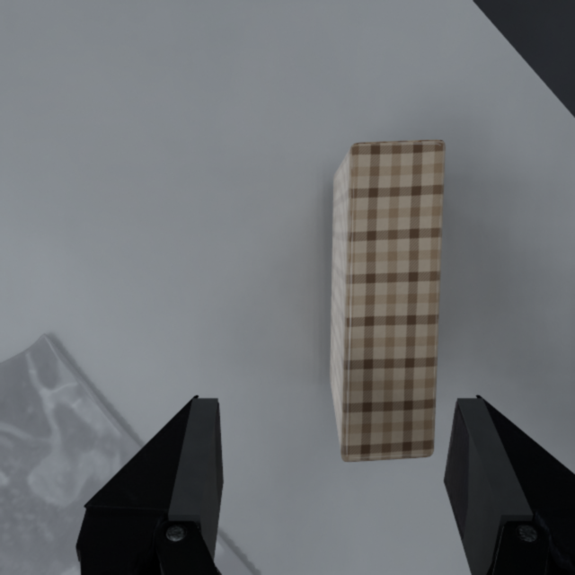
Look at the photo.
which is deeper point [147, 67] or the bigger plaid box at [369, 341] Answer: point [147, 67]
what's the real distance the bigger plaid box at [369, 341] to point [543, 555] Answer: 102 millimeters
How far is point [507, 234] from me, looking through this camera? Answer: 313 millimeters
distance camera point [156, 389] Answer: 320 millimeters
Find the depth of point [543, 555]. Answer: 117 millimeters
